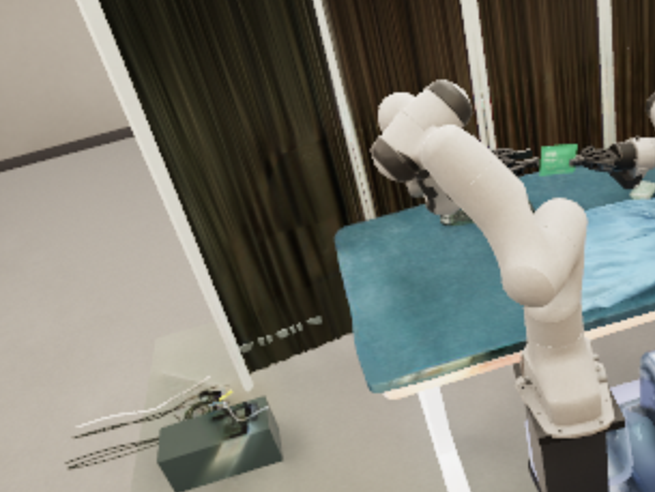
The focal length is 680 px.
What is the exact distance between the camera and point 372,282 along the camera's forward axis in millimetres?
1857

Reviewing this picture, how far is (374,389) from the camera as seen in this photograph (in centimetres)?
155.8

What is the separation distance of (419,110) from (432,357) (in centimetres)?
61.0

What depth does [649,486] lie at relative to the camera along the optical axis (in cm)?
147.2

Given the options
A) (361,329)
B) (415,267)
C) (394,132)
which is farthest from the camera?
(415,267)

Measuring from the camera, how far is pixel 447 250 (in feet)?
6.19

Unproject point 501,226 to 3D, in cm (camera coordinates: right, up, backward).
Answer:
(30.6, 3.4, -116.2)

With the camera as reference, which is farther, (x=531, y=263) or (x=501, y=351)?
(x=501, y=351)

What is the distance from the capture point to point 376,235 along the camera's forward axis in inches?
80.41

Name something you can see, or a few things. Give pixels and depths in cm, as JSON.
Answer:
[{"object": "light blue sweatpants", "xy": [649, 250], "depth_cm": 164.1}]

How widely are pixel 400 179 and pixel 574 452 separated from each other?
2.306 ft

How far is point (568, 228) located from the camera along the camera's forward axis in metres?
1.19

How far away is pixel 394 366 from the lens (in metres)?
1.57

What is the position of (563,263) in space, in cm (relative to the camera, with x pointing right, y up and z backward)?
(40.9, -3.0, -114.0)

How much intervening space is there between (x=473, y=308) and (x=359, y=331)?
0.953ft

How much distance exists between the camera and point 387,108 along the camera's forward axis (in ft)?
4.39

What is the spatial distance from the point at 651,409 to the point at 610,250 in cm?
43.0

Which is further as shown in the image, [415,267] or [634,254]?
[415,267]
